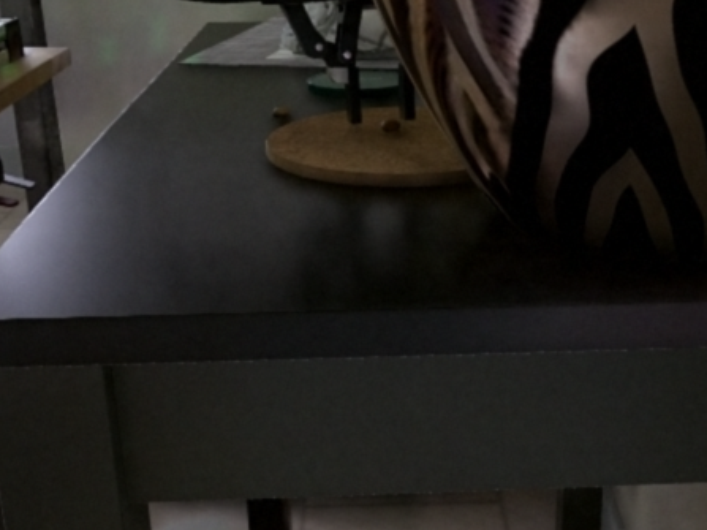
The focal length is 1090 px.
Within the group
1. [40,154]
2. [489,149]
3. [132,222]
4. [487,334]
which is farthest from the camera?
[40,154]

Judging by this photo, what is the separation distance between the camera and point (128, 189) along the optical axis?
0.651 m

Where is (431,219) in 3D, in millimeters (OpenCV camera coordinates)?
(42, -25, 582)

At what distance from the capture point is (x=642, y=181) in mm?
463

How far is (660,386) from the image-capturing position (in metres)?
0.506

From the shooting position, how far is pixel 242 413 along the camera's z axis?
0.511 meters

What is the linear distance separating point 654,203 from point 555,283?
0.056 metres

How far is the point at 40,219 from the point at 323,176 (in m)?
0.162

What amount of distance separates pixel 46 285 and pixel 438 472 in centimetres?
20.3

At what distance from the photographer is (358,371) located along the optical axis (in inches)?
19.82

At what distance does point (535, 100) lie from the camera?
45.4 centimetres

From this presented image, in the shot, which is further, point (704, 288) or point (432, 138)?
point (432, 138)

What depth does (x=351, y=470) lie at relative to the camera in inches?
20.54

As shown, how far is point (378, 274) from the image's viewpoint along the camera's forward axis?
50.6 cm

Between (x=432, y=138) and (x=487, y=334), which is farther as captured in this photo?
(x=432, y=138)

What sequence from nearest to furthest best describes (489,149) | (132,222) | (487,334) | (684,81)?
(684,81), (487,334), (489,149), (132,222)

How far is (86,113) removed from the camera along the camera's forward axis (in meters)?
1.482

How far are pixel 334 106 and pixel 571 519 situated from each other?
2.785 ft

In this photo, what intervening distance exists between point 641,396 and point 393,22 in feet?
0.692

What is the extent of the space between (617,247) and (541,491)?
4.065 ft

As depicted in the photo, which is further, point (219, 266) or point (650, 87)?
point (219, 266)

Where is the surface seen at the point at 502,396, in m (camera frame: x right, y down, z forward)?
(0.070, 0.062, 0.508)

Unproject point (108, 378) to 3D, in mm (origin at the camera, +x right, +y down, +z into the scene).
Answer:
(-110, 51, 496)
